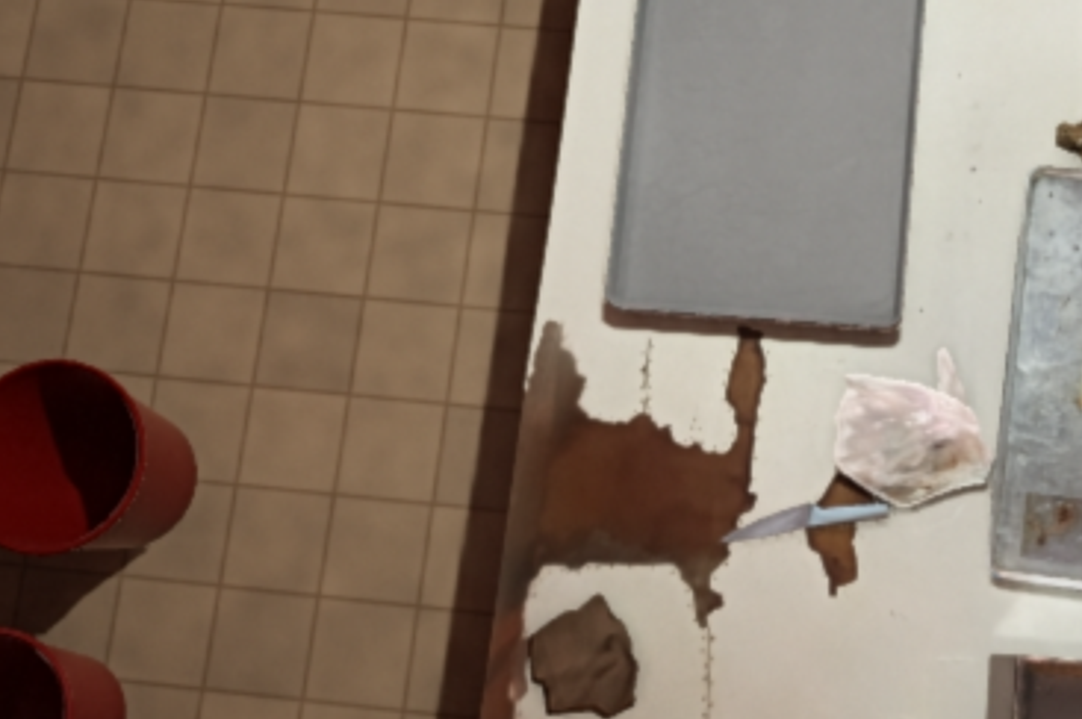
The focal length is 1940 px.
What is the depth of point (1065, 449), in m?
2.978
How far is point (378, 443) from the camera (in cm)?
393.2
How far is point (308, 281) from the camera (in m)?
4.018
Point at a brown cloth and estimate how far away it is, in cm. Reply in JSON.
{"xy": [602, 661], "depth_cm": 292.2}
